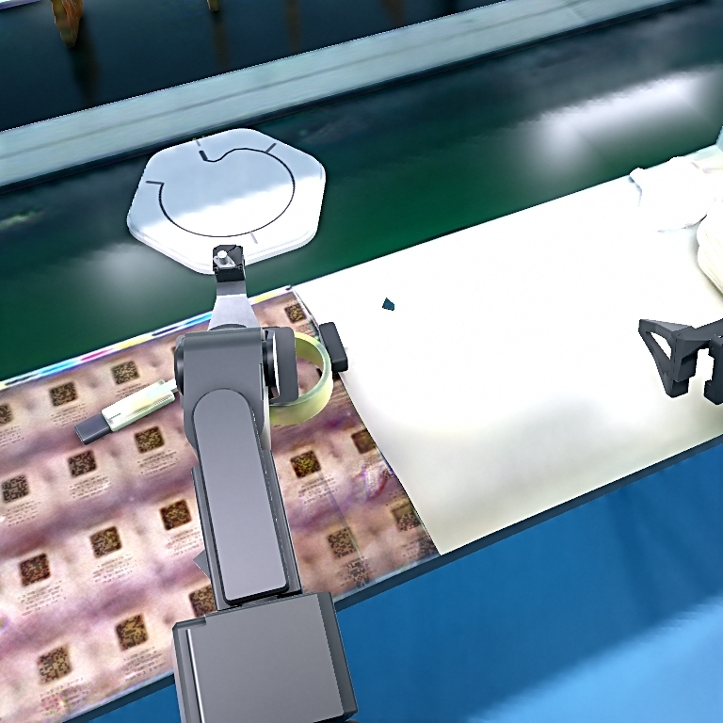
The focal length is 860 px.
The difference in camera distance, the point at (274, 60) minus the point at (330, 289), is 12.1 inches.
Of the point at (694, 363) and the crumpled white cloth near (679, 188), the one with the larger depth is the crumpled white cloth near (679, 188).
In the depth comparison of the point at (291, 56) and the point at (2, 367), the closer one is the point at (2, 367).
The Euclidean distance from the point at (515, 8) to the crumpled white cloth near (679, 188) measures 19.1 inches.
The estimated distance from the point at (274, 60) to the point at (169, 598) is 33.6 inches.
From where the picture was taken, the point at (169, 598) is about 30.1 inches away.
